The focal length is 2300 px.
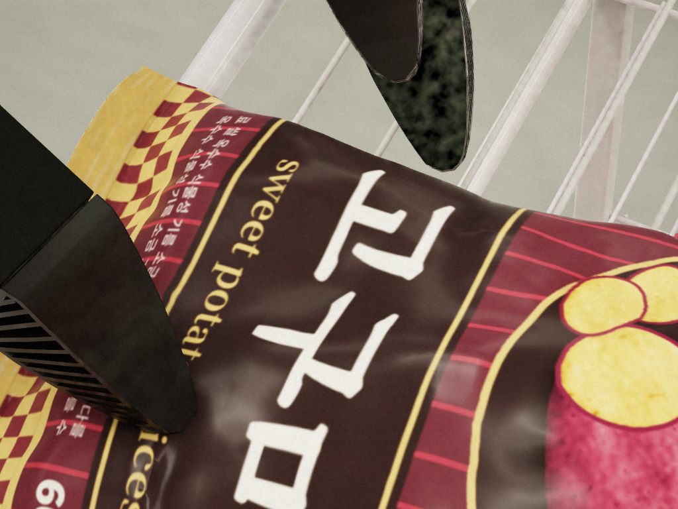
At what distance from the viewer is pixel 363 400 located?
463 millimetres

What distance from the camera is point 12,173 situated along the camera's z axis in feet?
1.441

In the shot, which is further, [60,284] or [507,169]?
[507,169]

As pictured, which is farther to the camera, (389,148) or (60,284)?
(389,148)

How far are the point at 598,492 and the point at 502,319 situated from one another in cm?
4.4

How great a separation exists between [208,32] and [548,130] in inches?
10.88

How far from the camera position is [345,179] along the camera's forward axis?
0.500 metres

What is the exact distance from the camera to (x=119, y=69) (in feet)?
5.742

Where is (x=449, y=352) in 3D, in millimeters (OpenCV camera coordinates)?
(22, 20, 465)

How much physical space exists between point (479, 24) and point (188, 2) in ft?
0.743

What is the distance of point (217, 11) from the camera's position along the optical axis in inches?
70.15

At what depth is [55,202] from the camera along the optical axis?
1.443 ft

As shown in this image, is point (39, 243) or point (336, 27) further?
point (336, 27)

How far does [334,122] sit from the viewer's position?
1.708 m

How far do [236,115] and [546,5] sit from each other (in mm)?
1272

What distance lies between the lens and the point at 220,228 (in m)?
0.494

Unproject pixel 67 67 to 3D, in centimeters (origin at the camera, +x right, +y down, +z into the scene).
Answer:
(-20.6, -14.2, 175.4)
